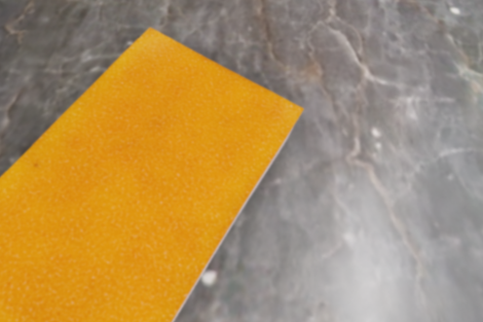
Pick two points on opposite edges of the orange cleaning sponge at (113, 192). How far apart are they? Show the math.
Real size ~ 6.9 cm
Endpoints: (41, 136), (207, 265)
Size in the image = sqrt((207 - 41)**2 + (265 - 136)**2) = 210 px
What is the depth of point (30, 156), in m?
0.133
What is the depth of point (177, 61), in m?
0.158
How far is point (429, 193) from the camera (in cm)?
16.4
